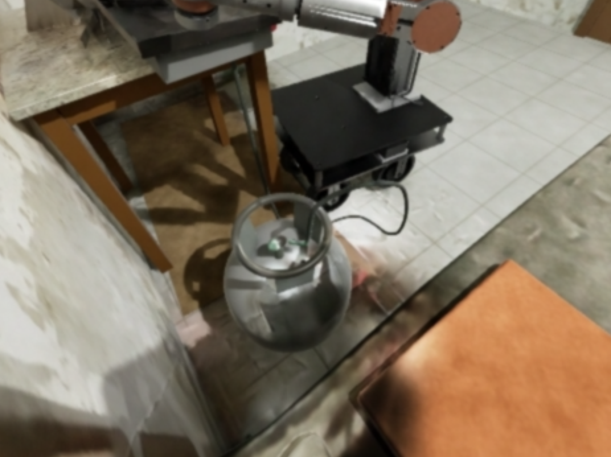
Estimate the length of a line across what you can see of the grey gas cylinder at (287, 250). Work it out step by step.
Physical span ~ 40.7 cm
Edges: (287, 192), (287, 352)
Apparent span = 352 - 192 = 160 px
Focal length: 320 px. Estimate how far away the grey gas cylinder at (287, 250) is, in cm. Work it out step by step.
Depth = focal length * physical span / apparent span = 320 * 40.7 / 160 = 81.4 cm
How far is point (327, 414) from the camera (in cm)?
23.9
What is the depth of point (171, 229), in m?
1.286
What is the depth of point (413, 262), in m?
1.146
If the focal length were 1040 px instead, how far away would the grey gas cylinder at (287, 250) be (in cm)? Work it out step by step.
Depth = focal length * physical span / apparent span = 1040 * 40.7 / 160 = 264.6 cm
